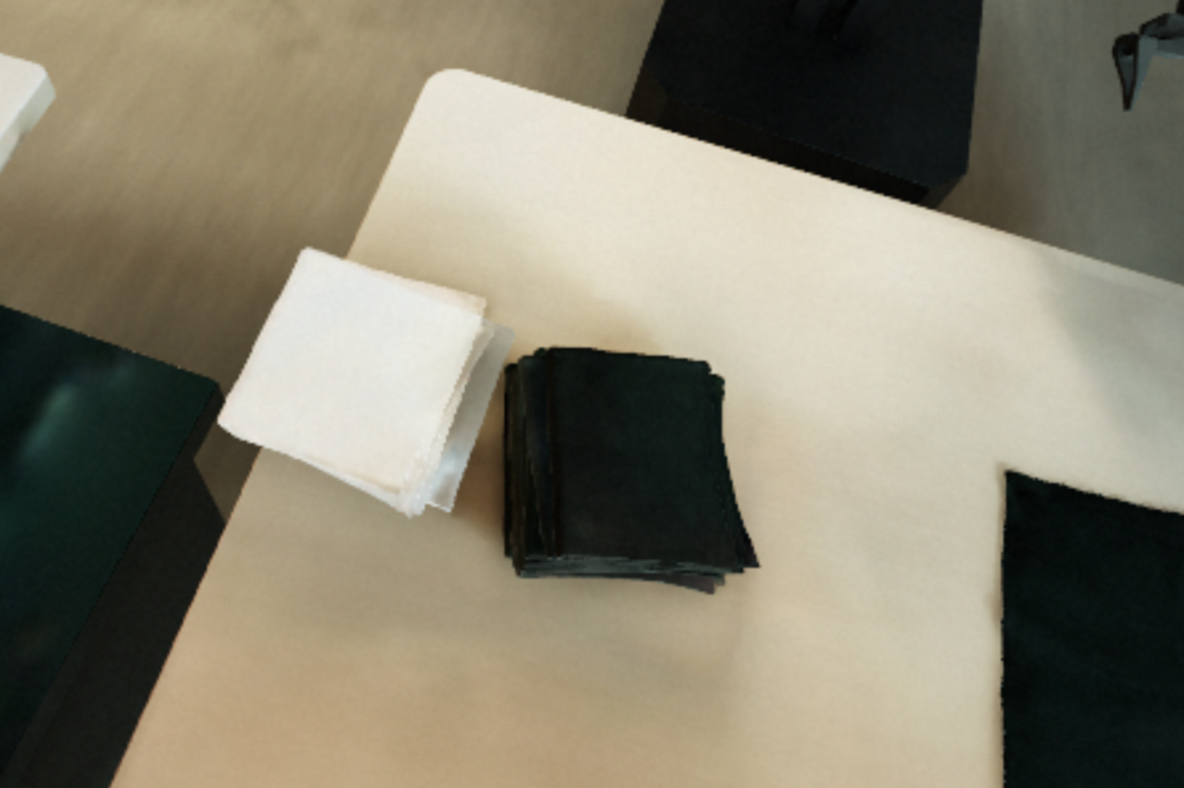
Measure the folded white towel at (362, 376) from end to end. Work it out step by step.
Physical span ~ 14.9 cm
Edge pixels: (263, 327), (445, 418)
Span in the image = sqrt((445 - 263)**2 + (418 - 327)**2) = 203 px
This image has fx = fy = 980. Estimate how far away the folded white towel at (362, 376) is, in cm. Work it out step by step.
Distance from the camera = focal length * physical span / span in the image = 980 * 14.9 / 203 = 71.9 cm
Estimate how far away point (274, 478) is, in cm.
76.1
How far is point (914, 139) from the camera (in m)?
1.75
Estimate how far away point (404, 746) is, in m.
0.68
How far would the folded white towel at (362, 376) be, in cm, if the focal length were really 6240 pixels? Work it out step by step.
Distance from the camera = focal length * physical span / span in the image = 6240 * 14.9 / 203 = 458.0 cm
